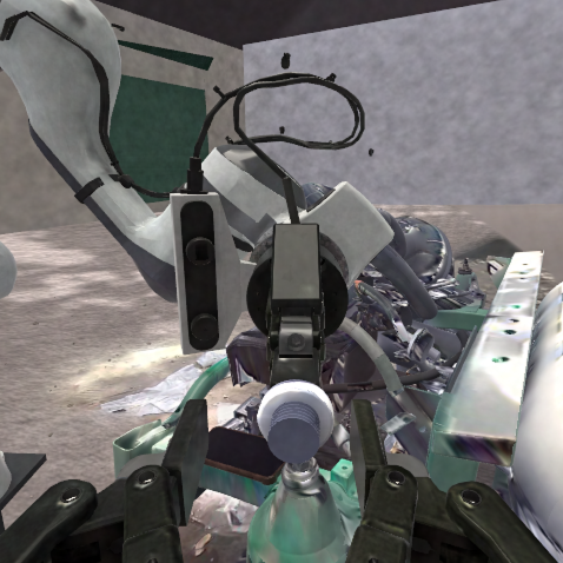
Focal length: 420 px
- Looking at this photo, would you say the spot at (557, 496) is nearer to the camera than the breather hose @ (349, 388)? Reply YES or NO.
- YES
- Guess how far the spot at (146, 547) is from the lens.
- 3.7 in
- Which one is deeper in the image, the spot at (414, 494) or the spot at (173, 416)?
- The spot at (173, 416)
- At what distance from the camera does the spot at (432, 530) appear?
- 4.3 in
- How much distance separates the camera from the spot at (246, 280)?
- 13.7 in
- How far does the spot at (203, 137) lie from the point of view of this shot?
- 12.3 in
